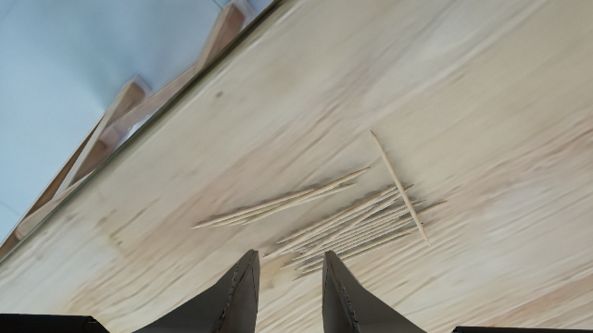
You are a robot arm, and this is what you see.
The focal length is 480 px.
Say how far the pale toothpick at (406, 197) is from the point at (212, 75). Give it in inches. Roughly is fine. 4 inches.
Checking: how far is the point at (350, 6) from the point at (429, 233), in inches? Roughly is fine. 4 inches.
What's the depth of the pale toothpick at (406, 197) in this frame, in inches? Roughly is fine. 8 inches.
